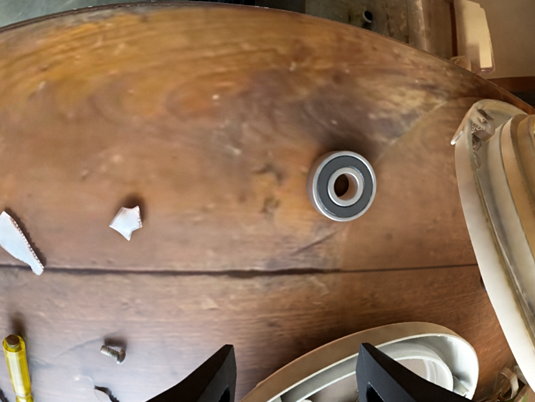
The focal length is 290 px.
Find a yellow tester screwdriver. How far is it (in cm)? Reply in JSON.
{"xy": [21, 372], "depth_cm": 10.7}
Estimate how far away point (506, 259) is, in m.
0.09
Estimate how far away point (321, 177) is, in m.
0.12
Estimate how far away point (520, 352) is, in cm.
7.3
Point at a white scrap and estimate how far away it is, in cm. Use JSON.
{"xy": [7, 238], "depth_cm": 9.7}
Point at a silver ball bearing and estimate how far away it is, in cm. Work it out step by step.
Location: (355, 171)
Edges: (309, 168), (372, 200)
Size in pixels = sqrt((372 - 309)^2 + (200 - 168)^2) = 71 px
Real size ≈ 3.3 cm
Depth = focal length * real size / size in pixels = 290 * 3.3 / 71 = 13.5 cm
